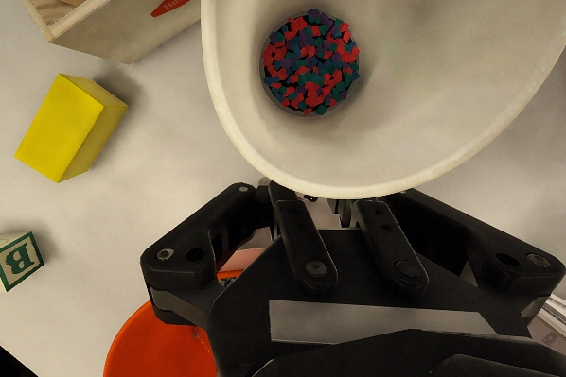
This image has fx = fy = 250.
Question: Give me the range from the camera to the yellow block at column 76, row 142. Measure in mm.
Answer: 145

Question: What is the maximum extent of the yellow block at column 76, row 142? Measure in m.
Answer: 0.064

